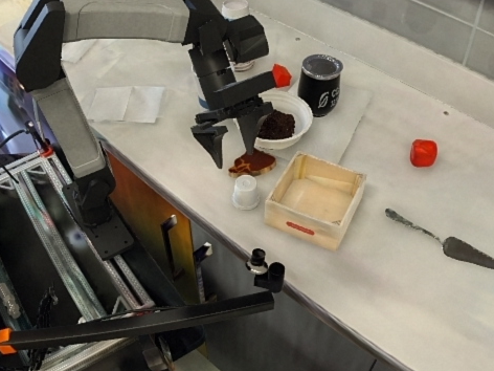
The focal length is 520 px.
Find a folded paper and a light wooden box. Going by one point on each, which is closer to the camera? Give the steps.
Folded paper: at (155, 97), depth ≈ 114.1 cm
Light wooden box: at (328, 194), depth ≈ 94.3 cm
Compare the depths: 94.3 < 114.1
Answer: light wooden box
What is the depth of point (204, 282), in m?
1.102
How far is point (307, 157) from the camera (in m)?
0.937
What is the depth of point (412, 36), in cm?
115.2
